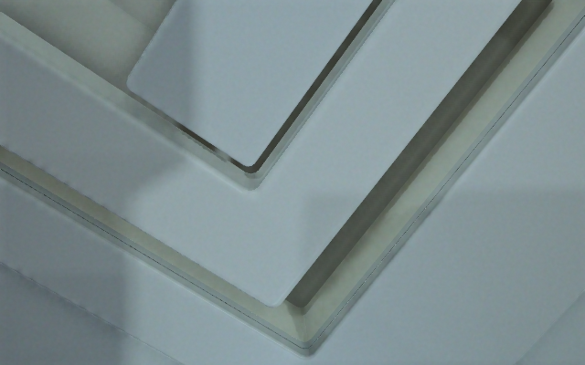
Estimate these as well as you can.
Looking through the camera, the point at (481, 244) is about 6 centimeters away.
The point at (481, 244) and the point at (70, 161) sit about 4 centimeters from each other.
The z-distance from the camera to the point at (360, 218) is 7 centimeters.
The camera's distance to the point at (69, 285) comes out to 6 centimeters.
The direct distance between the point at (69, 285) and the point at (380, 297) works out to 3 centimeters.
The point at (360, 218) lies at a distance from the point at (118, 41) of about 3 centimeters.
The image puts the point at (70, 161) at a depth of 6 centimeters.
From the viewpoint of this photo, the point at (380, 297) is 6 centimeters away.
